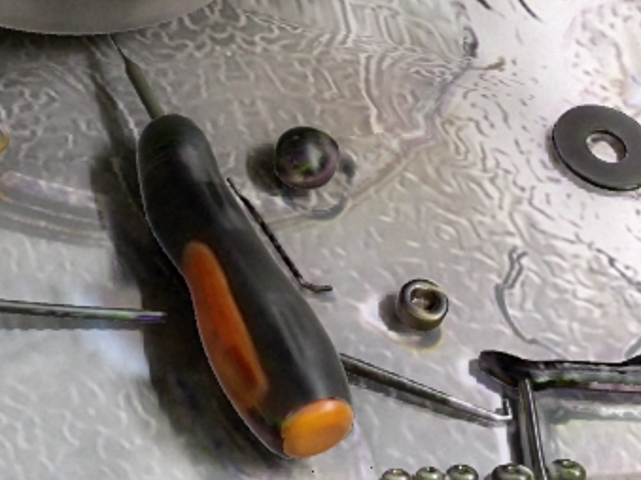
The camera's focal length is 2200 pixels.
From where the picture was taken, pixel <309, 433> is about 0.402 m away.
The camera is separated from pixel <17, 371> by 0.413 m.
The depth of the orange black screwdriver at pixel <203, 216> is 0.429 m.
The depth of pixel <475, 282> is 0.455 m.
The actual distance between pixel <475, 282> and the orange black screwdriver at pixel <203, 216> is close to 0.062 m.
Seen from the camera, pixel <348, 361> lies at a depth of 0.429 m.
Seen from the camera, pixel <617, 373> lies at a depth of 0.443 m.
